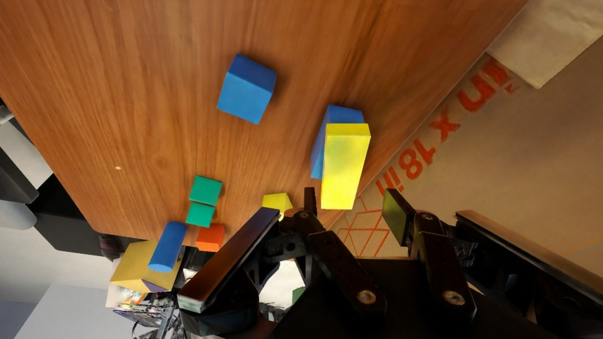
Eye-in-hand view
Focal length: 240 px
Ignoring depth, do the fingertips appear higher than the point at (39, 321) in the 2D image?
yes
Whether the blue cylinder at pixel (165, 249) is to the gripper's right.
no
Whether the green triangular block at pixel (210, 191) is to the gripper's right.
no
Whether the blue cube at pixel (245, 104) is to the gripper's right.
no
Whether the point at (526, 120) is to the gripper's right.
yes
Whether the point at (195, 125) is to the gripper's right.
no
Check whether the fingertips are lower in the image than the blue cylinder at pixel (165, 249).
no
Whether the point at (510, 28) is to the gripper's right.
yes
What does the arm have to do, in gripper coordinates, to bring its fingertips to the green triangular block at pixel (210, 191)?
left 136 mm, down 35 mm and forward 87 mm
